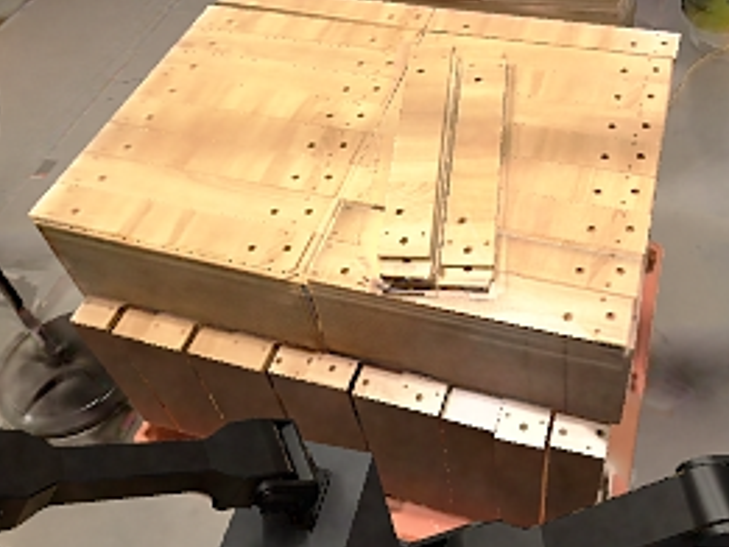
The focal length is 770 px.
distance between the spot at x=141, y=233 and the drilled board at x=420, y=121 (feet):
1.8
distance between the spot at x=375, y=43 and the piled board at x=358, y=85 (feet):
0.5
distance between the spot at x=473, y=154 and the spot at x=233, y=353 (feet):
2.1
distance between the spot at x=599, y=224 and the spot at x=294, y=503 (feet):
2.5
distance camera to the spot at x=6, y=375 (feet):
7.7
farther target (the spot at x=375, y=43, the spot at x=294, y=503):
spot at x=375, y=43
the spot at x=599, y=224 distance to camera (feet):
4.4
